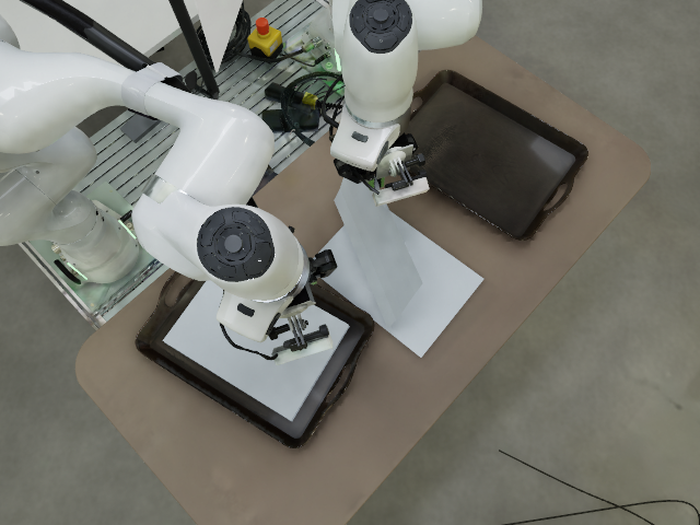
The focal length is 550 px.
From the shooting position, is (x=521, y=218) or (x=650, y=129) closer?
(x=521, y=218)

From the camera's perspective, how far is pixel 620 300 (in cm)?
204.7

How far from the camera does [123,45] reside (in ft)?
1.949

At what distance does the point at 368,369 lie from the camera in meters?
1.055

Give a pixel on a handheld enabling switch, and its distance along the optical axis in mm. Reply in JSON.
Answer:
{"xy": [300, 104], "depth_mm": 1420}

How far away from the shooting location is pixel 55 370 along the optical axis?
198.1cm

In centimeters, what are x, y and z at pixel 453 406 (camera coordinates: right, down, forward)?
(35.9, 49.9, 191.5)

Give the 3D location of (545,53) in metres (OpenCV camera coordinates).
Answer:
(0.875, -0.939, 2.473)

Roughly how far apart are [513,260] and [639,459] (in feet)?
3.795

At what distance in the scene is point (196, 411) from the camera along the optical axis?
103.0cm

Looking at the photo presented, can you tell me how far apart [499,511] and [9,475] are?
163.4 cm

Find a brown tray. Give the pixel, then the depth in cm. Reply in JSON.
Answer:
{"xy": [491, 152], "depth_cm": 123.0}

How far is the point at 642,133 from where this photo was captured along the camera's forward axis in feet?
7.579

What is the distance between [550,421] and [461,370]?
1024mm

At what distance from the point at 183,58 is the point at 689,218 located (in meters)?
2.240

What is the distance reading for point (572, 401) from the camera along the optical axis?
1.915m

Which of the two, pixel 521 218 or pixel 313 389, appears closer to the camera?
pixel 313 389

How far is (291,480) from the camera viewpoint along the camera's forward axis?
0.982 m

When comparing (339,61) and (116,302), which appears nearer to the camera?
(116,302)
